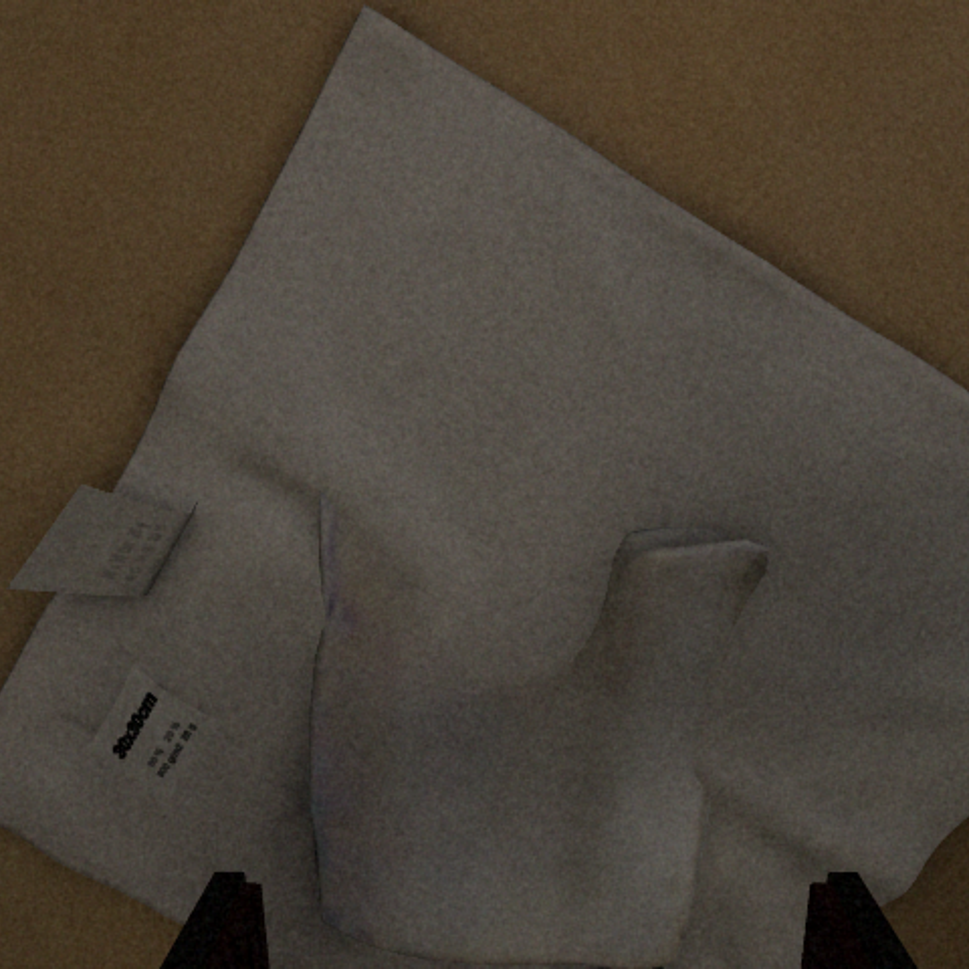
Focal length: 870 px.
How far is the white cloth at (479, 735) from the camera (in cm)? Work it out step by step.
Physical size ≈ 12.9 cm
Endpoints: (308, 719), (692, 755)
Size in pixels = √((692 − 308)² + (755 − 719)²) = 386 px
Distance = focal length × physical size / size in pixels = 870 × 12.9 / 386 = 29.1 cm
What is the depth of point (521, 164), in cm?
24.5
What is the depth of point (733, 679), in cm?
28.6
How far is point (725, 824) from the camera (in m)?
0.306
